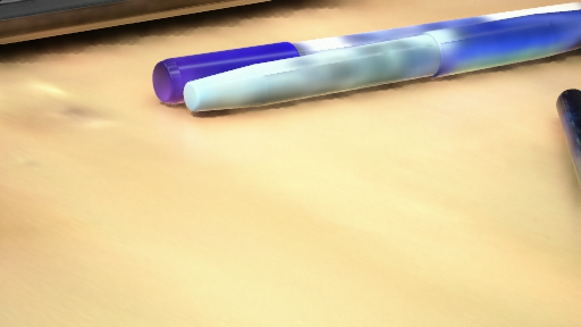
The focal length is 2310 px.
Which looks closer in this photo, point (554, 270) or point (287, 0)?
point (554, 270)

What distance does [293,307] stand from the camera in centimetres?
46.3

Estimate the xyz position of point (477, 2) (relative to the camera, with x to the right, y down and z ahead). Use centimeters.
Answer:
(5.7, -4.9, 69.9)

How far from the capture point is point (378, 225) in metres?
0.51

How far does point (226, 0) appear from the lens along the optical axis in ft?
2.18

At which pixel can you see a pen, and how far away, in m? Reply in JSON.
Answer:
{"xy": [321, 69], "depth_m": 0.596}

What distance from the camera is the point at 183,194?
1.727ft

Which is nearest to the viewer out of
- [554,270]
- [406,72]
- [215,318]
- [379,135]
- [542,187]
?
[215,318]

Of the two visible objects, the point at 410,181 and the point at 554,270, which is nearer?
the point at 554,270

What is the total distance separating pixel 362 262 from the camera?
1.601ft

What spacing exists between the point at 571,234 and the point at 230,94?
113 mm

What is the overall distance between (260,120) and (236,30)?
3.42 inches

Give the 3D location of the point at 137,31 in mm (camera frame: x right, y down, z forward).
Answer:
(-44, -38, 659)

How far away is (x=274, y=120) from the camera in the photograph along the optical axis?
1.907 ft

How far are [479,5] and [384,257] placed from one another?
219mm

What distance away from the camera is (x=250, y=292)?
0.47 metres

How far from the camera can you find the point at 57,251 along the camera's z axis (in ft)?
1.61

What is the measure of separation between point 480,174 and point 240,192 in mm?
59
